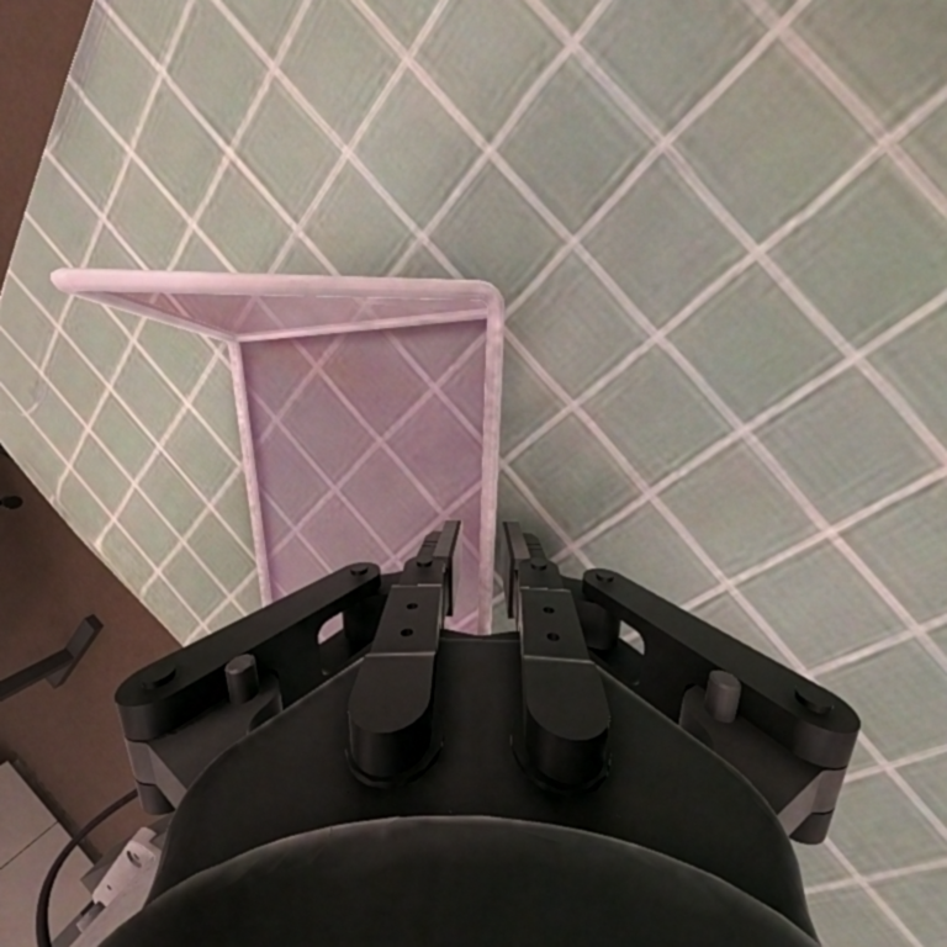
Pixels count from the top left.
Find: distance between gripper tips and pixel (122, 114).
Answer:
It measures 26.8 cm.
Find: distance between gripper tips and pixel (461, 233).
Answer:
It measures 12.6 cm.
Find: distance between gripper tips and pixel (485, 85).
Answer:
It measures 17.2 cm.
